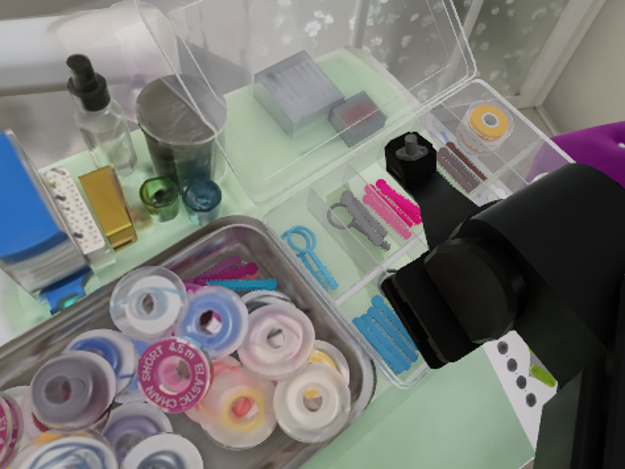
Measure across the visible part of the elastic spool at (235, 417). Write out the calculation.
True size ~ 5.4 cm
Edge pixels: (221, 446), (256, 376)
Size in the image = sqrt((256 - 221)**2 + (446 - 376)**2) = 78 px
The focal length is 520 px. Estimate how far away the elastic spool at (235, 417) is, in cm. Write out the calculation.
Distance = focal length * true size / size in the image = 520 * 5.4 / 78 = 36.0 cm
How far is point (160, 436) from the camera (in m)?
0.355
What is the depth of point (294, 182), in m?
0.453
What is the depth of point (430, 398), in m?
0.438
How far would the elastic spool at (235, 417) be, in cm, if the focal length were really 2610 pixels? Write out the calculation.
Distance = focal length * true size / size in the image = 2610 * 5.4 / 78 = 180.7 cm
